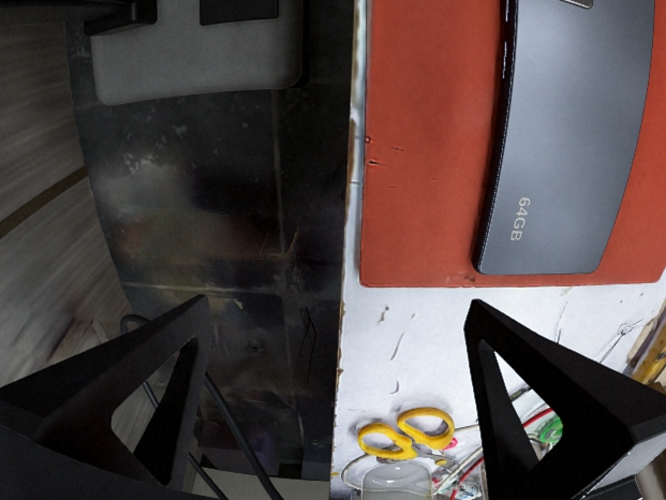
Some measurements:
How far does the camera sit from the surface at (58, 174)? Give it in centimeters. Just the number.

77.2

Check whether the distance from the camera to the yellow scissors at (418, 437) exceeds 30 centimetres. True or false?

false

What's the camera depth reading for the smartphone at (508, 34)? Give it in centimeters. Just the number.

10.1

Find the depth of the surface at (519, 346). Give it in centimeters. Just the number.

7.7

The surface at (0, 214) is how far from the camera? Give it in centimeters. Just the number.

56.7

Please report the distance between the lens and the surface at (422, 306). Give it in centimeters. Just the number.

17.9

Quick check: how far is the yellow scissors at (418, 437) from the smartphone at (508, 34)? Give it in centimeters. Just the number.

25.9

